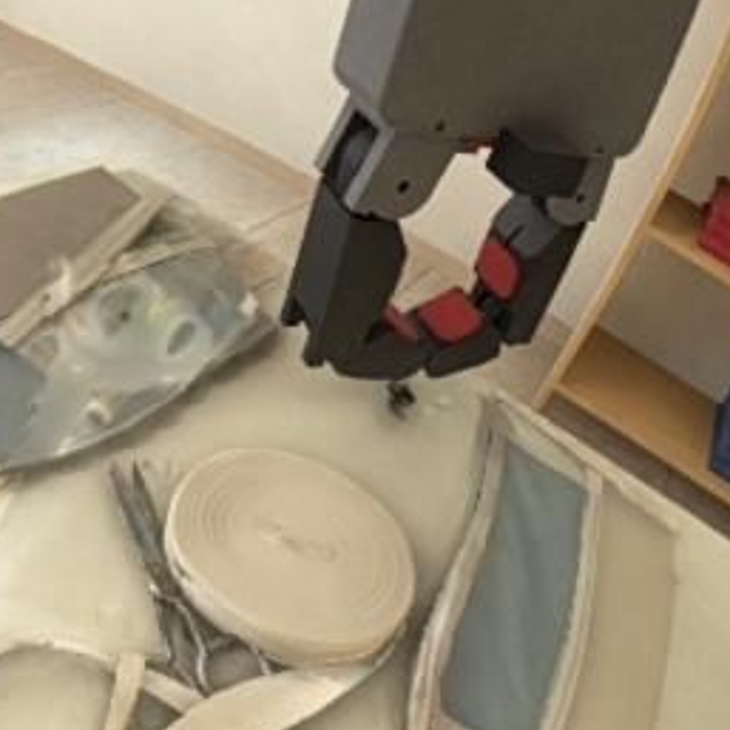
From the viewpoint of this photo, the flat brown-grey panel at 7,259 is 38 centimeters away.
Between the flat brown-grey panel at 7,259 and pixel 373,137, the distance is 24 centimeters.
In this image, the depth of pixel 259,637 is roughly 27 centimeters.
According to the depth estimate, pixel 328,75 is 203 centimeters from the camera.
